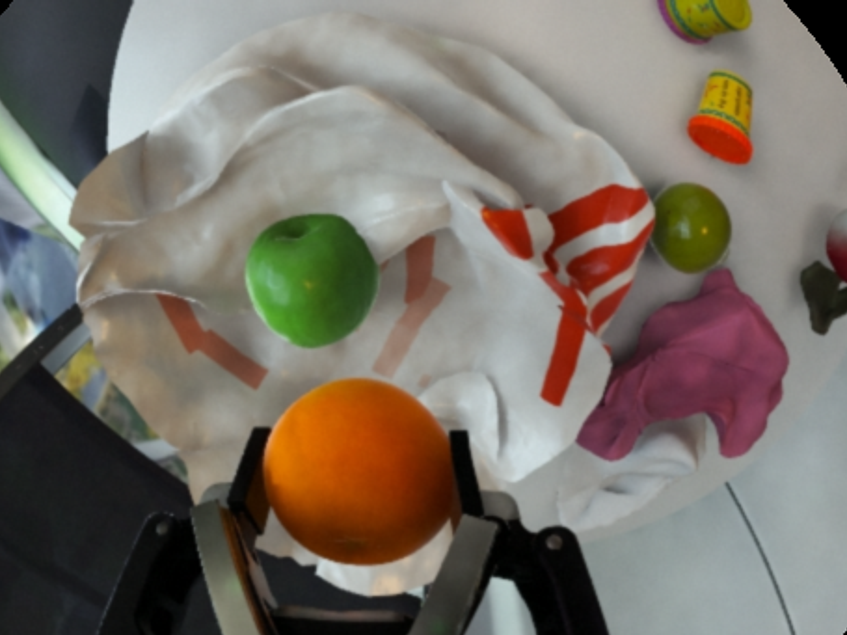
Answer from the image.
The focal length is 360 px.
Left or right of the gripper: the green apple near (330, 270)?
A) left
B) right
A) left

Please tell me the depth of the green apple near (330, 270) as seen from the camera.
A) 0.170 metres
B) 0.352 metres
A) 0.170 metres

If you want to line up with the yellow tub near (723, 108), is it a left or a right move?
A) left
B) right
B) right

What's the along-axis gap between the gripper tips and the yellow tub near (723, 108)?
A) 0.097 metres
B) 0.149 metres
A) 0.097 metres

